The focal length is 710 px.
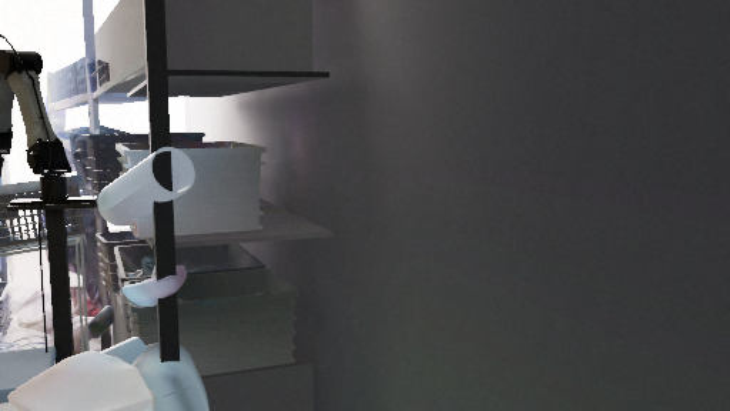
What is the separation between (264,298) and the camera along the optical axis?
180.3 cm

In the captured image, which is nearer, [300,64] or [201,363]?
[300,64]

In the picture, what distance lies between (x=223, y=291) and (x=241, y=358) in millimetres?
302

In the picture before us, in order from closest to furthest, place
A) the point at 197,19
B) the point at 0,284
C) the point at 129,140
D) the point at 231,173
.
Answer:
the point at 197,19 < the point at 231,173 < the point at 129,140 < the point at 0,284

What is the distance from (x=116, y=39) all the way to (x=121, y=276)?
69.0 centimetres

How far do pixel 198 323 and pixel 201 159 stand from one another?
17.00 inches

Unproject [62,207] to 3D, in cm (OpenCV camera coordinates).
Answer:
(-76.0, 0.5, 176.9)

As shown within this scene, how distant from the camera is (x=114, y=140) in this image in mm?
2528

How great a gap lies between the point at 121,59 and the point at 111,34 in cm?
24.0

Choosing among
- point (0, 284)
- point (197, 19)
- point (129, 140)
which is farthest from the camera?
point (0, 284)

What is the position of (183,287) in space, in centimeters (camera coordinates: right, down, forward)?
(-52.2, 23.5, 202.4)

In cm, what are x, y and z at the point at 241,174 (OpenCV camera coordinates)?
(-28.7, -7.1, 164.4)

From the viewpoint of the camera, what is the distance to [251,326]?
1804mm

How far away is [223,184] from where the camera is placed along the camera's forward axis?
64.23 inches

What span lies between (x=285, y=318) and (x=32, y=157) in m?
0.753

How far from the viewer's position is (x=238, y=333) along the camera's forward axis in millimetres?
1805

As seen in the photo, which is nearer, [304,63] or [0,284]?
[304,63]

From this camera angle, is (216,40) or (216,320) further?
(216,320)

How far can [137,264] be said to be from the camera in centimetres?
253.5

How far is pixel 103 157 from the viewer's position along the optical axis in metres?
2.520

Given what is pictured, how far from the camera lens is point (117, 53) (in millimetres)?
2051

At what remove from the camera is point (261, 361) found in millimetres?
1842

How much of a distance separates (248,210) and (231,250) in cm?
95.9
